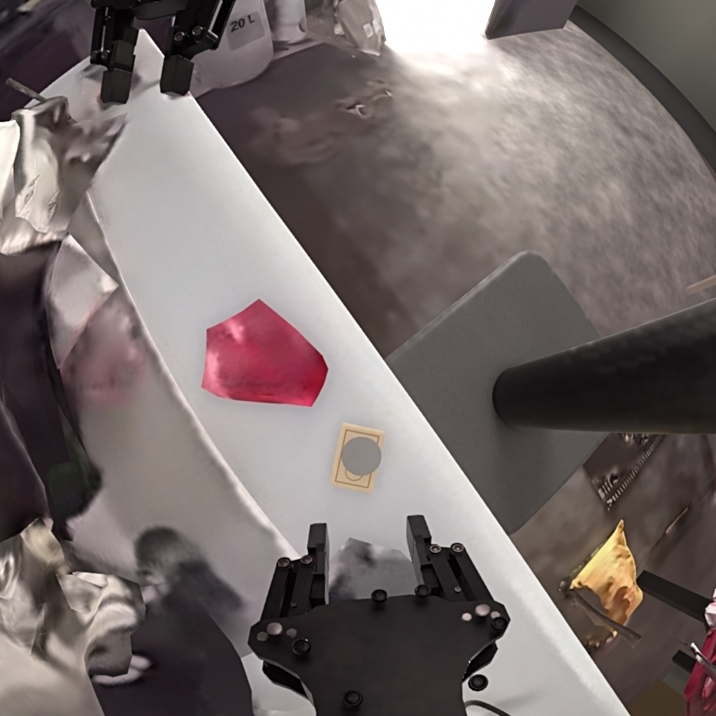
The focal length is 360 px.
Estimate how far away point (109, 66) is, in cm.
10.8
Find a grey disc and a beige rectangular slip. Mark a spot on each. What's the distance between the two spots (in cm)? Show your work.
Grey disc: at (359, 463), depth ≈ 19.7 cm
Beige rectangular slip: at (345, 435), depth ≈ 20.1 cm
Difference across the image ≈ 1.8 cm
Depth difference = 20.1 - 19.7 = 0.4 cm
Straight-line distance = sqrt(difference across the image^2 + depth difference^2) = sqrt(1.8^2 + 0.4^2) = 1.8 cm
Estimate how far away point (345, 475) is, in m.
0.20
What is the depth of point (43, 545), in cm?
8.0
